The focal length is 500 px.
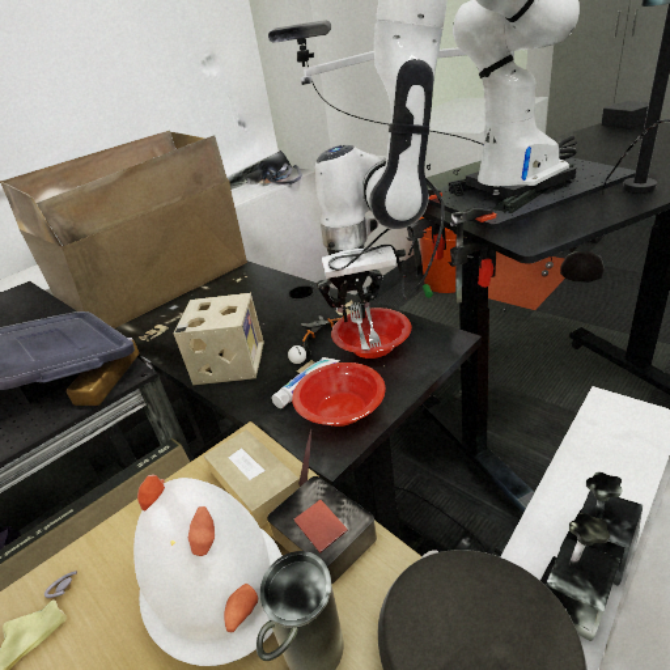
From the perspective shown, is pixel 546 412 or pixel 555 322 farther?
pixel 555 322

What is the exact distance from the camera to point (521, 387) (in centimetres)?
202.4

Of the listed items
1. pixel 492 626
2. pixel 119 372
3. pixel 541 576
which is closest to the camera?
pixel 492 626

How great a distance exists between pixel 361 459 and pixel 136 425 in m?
1.433

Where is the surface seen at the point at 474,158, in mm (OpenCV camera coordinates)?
(743, -938, 2644)

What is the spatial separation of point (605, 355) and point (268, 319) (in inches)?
57.14

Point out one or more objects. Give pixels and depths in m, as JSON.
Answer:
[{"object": "large cardboard box", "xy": [176, 224], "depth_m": 1.377}, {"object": "white plush toy", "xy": [187, 547], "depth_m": 0.514}, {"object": "black box", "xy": [339, 530], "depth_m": 0.662}, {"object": "blue-grey plastic lid", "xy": [55, 338], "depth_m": 1.092}, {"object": "dark metal cup", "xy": [302, 573], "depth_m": 0.546}, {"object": "wooden shape sorter cube", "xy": [240, 326], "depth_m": 1.014}]

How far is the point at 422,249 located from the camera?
8.843 feet

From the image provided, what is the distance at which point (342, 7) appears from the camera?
6.652 feet

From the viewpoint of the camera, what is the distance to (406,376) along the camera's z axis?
3.363 feet

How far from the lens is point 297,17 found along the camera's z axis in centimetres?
198.5

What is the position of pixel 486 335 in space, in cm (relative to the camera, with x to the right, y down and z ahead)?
(43.0, 0.2, 141.1)

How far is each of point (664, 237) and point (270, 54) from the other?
1.729 meters

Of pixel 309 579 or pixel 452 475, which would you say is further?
pixel 452 475

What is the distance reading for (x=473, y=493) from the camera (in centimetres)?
163.2

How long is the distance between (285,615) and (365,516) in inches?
7.69

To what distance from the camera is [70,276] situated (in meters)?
1.241

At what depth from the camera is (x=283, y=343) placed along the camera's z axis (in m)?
1.189
